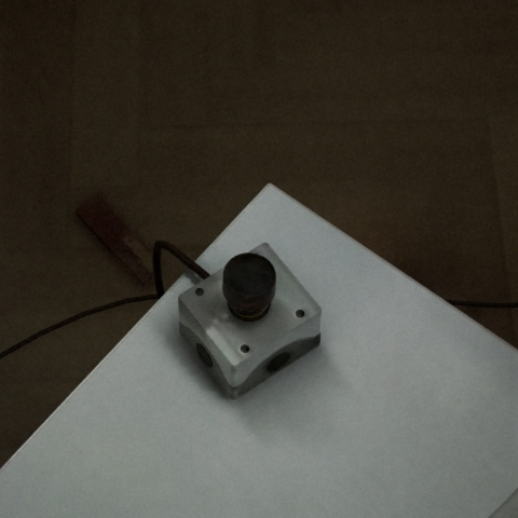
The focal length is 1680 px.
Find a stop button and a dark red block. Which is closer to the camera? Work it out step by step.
Stop button: pixel (231, 318), depth ≈ 120.3 cm
Dark red block: pixel (119, 243), depth ≈ 212.8 cm
Compare the depths: 120.3 < 212.8
Answer: stop button
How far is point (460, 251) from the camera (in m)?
2.12
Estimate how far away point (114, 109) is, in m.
2.25
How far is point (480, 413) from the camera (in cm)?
122.2
